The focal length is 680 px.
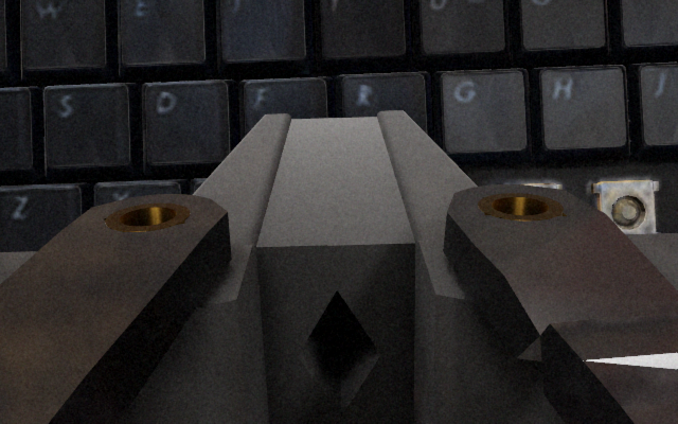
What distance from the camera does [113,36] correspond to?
126 mm

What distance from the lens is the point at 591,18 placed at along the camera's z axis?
0.124 m

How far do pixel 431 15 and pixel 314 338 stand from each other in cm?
7.6

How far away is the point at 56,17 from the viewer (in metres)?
0.125

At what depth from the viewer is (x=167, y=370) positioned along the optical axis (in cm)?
4.7

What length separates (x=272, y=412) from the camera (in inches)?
2.50

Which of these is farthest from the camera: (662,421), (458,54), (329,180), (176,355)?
(458,54)

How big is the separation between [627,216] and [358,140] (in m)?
0.061

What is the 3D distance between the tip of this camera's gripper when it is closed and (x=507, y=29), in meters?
0.046

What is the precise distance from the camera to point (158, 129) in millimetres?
125

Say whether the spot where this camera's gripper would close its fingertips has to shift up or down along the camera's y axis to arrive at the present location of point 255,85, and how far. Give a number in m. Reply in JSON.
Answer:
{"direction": "up", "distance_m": 0.019}

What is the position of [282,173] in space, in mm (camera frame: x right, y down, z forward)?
(-7, -4, 79)

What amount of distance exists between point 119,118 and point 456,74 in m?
0.063

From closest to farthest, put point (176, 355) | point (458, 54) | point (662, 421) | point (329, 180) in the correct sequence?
point (662, 421) → point (176, 355) → point (329, 180) → point (458, 54)

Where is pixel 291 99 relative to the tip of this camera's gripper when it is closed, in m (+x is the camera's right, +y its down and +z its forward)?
(-0.008, -0.017, 0.015)

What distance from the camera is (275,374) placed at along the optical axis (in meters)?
0.062

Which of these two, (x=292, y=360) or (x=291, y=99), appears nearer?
(x=292, y=360)

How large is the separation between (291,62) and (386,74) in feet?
0.057

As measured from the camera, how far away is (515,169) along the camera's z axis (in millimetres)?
128

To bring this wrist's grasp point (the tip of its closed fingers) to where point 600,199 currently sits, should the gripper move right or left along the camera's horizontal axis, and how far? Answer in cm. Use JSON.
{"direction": "right", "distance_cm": 4.9}

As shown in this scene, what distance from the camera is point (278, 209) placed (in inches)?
2.64

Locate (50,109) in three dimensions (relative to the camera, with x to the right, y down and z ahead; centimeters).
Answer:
(-5.3, -1.9, 12.5)

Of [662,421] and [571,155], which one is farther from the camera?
[571,155]

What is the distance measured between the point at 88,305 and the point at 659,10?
121 mm

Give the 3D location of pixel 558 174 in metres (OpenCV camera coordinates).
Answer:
(0.041, -0.007, 0.128)

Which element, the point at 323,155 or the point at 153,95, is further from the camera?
the point at 153,95
